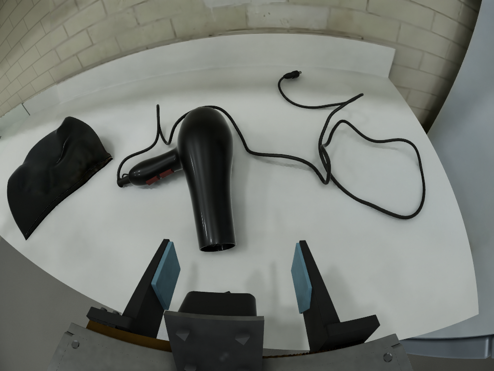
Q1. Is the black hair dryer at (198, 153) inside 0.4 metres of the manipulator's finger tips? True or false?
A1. true

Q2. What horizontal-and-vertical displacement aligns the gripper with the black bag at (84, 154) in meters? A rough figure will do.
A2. left: 0.32 metres; up: 0.01 metres

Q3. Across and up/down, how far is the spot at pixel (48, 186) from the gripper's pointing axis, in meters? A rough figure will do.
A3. left: 0.41 metres; down: 0.03 metres

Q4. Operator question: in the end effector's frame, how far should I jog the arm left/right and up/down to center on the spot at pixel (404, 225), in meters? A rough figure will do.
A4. right: 0.24 metres; down: 0.05 metres

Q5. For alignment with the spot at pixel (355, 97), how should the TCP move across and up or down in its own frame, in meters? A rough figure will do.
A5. right: 0.19 metres; up: 0.11 metres

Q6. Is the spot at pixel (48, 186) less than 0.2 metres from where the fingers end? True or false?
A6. false

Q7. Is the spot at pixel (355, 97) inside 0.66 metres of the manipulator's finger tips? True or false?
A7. true

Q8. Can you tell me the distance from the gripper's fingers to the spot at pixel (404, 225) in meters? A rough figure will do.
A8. 0.26 metres

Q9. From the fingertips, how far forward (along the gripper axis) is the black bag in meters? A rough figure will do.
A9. 0.23 metres

